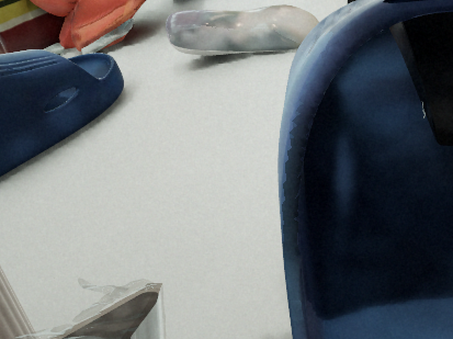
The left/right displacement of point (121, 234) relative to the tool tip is 11.8 centimetres left.
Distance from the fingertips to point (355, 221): 9.8 centimetres.
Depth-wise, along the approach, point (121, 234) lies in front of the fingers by 29.3 centimetres.
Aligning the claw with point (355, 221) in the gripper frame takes 1.4 centimetres right and 2.6 centimetres down.
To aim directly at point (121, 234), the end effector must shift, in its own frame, down.
